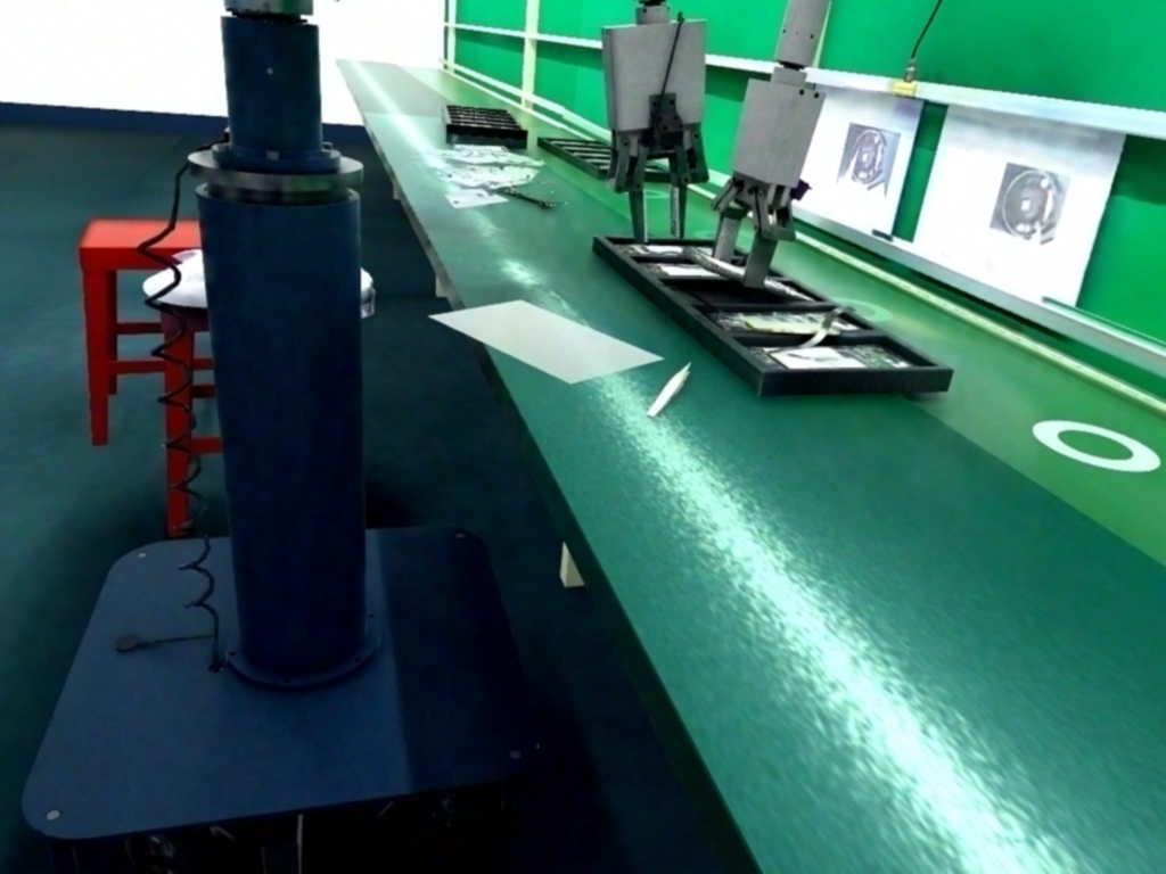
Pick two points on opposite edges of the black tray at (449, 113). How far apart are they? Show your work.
True span ≈ 20.2 cm
Edges: (442, 118), (523, 125)
Apparent span = √((523 - 442)² + (125 - 118)²) = 81 px
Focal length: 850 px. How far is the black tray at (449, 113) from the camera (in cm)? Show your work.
Depth = focal length · true span / apparent span = 850 · 20.2 / 81 = 212.0 cm
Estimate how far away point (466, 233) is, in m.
1.19
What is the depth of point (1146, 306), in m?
0.85
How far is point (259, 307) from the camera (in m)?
0.83
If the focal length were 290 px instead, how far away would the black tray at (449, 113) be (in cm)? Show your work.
Depth = focal length · true span / apparent span = 290 · 20.2 / 81 = 72.3 cm
